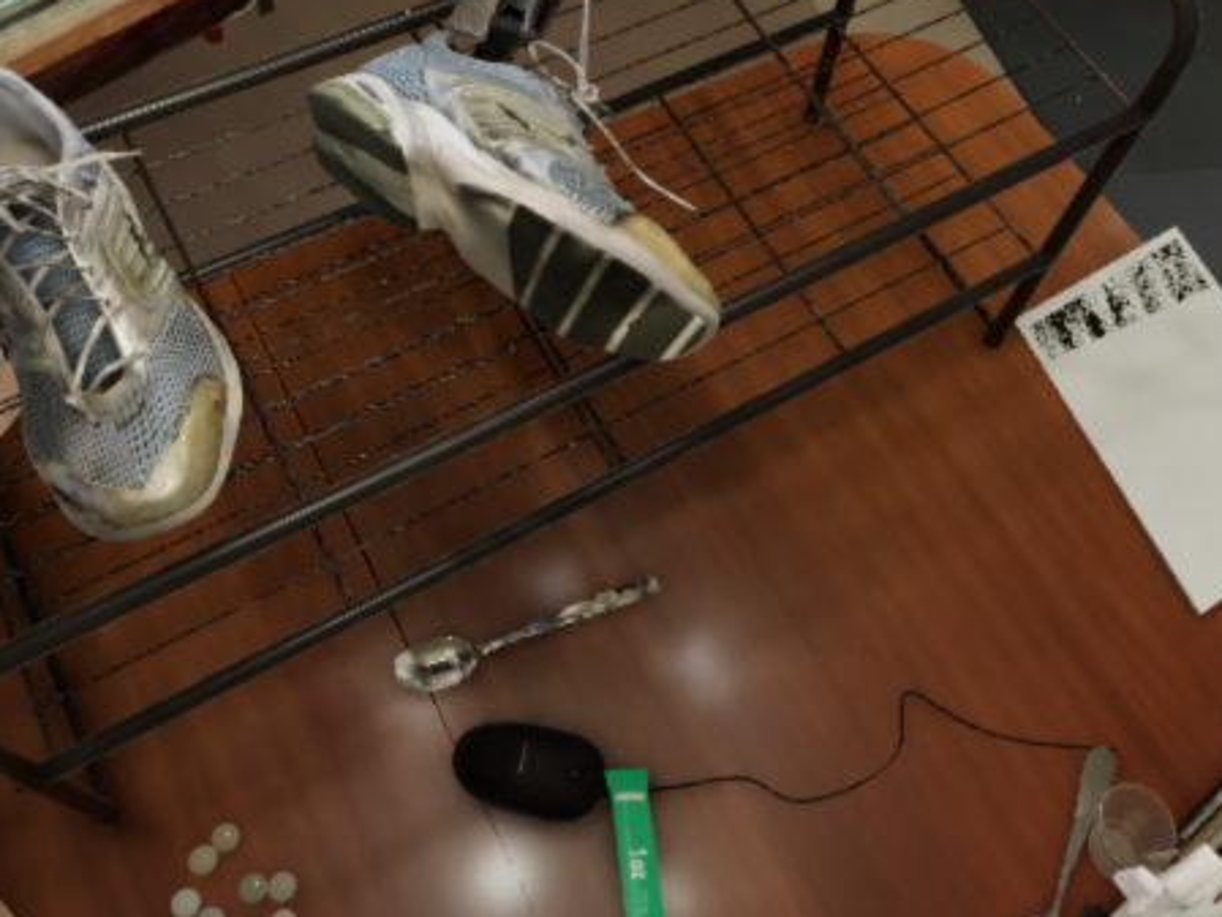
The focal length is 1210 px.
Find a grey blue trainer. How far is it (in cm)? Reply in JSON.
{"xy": [510, 123], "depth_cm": 65.2}
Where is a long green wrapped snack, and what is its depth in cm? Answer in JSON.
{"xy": [640, 891], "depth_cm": 80.9}
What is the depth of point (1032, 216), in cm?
114.4
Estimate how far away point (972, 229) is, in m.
1.131
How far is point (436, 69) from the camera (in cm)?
67.4
